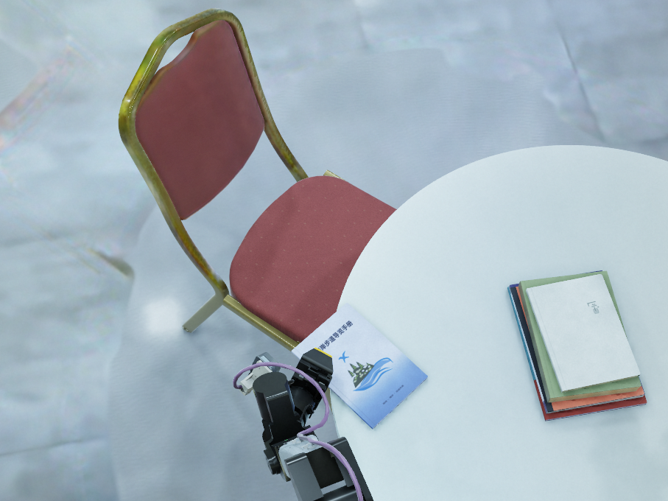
Which is nearer in depth, the orange notebook near (516, 295) or the chair near (318, 247)? Return JSON. -> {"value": "orange notebook"}
Say which is nearer to the lens: the spot at pixel (462, 45) or the green book near (554, 395). Return JSON. -> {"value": "green book near (554, 395)"}
depth from camera for the white book near (571, 325)
Give it in meters. Return JSON. -> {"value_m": 2.04}
